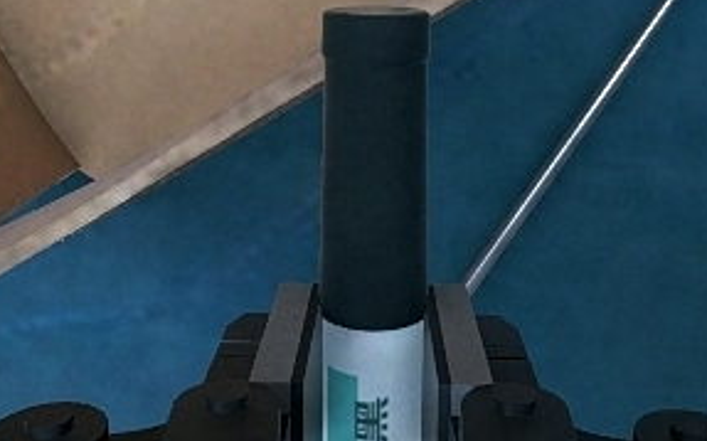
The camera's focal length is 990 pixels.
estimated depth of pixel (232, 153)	30.7 cm
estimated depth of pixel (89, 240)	31.8 cm
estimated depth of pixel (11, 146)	28.0 cm
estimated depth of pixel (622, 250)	30.6 cm
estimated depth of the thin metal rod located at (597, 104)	29.0 cm
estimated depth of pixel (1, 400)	33.7 cm
